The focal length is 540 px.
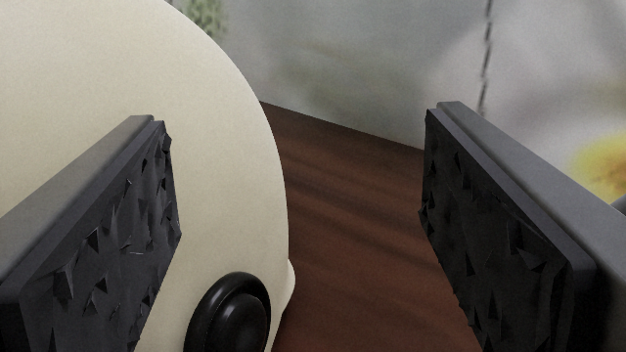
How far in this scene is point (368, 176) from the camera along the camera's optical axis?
1.357ft

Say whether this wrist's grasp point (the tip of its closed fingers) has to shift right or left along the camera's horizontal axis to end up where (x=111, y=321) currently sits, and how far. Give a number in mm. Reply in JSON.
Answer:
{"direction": "left", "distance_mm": 20}

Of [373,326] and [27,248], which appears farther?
[373,326]

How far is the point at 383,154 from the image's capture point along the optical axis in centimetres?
46.4

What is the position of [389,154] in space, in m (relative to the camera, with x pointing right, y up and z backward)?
(0.066, 0.018, -0.464)

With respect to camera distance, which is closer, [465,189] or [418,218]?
[465,189]

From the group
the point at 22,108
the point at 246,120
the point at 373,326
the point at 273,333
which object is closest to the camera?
the point at 22,108

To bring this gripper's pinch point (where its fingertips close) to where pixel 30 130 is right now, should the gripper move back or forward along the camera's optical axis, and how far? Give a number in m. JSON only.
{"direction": "forward", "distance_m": 0.028}

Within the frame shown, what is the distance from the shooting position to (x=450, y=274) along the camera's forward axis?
78 millimetres

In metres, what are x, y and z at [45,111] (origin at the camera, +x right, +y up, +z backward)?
(-0.062, 0.015, -0.124)

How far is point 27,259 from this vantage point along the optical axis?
0.154 ft

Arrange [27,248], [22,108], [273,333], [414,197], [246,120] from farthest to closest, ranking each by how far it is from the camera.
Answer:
[414,197]
[273,333]
[246,120]
[22,108]
[27,248]

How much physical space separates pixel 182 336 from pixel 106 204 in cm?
10.5

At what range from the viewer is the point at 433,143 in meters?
0.084

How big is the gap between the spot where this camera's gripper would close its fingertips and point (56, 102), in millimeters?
69

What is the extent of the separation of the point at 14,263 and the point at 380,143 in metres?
0.454

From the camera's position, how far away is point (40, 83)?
0.410 ft

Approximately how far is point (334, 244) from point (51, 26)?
0.689 ft

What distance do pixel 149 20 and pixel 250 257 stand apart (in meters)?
0.083

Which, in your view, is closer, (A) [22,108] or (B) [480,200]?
(B) [480,200]

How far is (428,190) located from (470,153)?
0.075 ft

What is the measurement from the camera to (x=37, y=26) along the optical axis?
130 millimetres

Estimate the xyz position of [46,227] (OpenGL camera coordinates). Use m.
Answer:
(-0.026, -0.005, -0.052)

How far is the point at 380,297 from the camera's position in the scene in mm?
270

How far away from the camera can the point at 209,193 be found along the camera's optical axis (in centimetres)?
16.1

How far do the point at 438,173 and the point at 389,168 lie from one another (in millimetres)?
355

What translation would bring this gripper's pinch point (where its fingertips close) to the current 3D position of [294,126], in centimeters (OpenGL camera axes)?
(-1.5, 4.6, -41.2)
